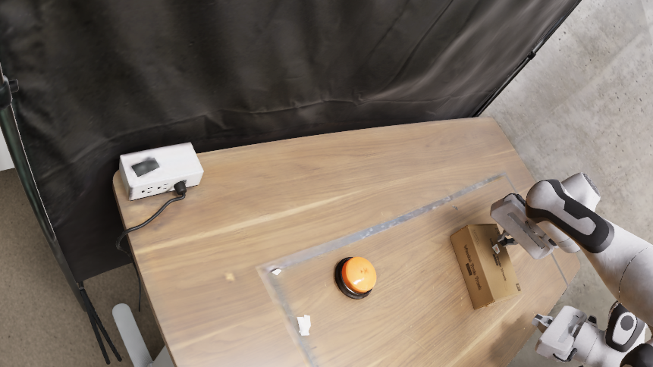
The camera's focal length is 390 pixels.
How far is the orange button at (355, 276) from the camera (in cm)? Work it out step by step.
True size ≈ 8.3 cm
Edge pixels: (355, 257), (355, 299)
Apparent size = 299 − 257 = 42 px
Distance = focal length × true size ÷ apparent size = 390 × 8.3 ÷ 42 = 77.1 cm
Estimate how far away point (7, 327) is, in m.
1.090
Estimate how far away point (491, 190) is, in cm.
117.8
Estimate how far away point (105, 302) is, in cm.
131.5
